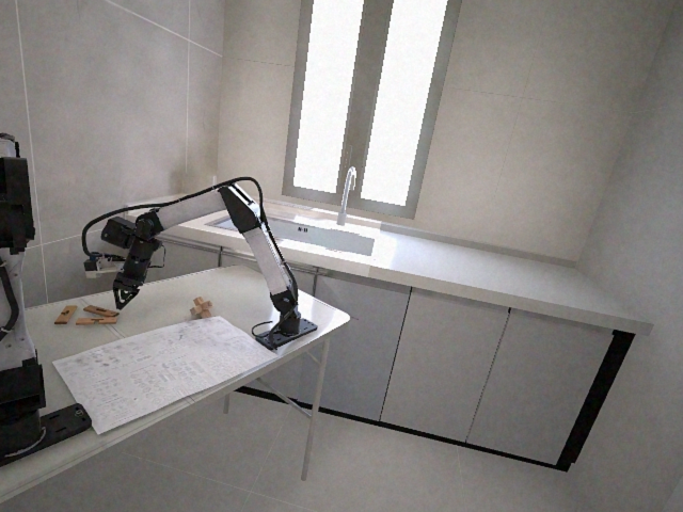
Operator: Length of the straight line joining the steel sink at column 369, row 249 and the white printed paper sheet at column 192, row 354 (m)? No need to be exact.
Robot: 1.15
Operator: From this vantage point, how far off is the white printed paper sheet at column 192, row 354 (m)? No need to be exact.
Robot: 0.93
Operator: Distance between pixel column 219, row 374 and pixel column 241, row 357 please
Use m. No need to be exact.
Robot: 0.09
